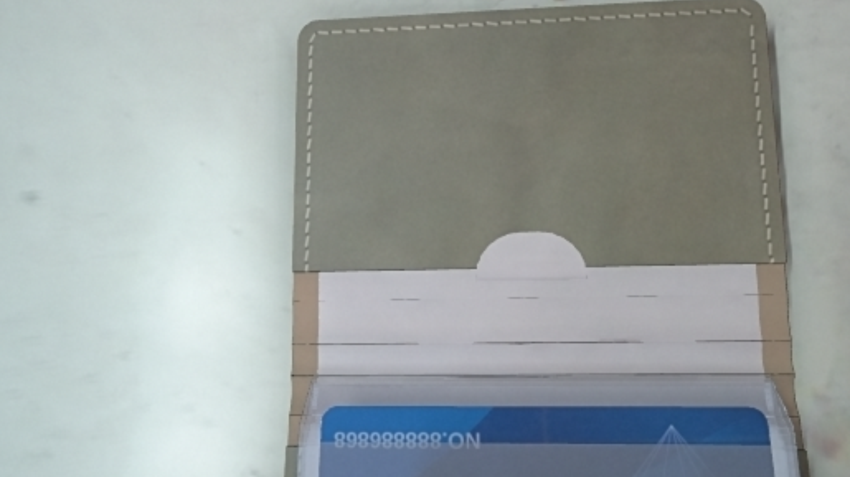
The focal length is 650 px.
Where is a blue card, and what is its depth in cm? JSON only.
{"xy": [598, 426], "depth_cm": 12.4}
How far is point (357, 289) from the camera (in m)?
0.14
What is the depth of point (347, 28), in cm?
14.9
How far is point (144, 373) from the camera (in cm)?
14.6
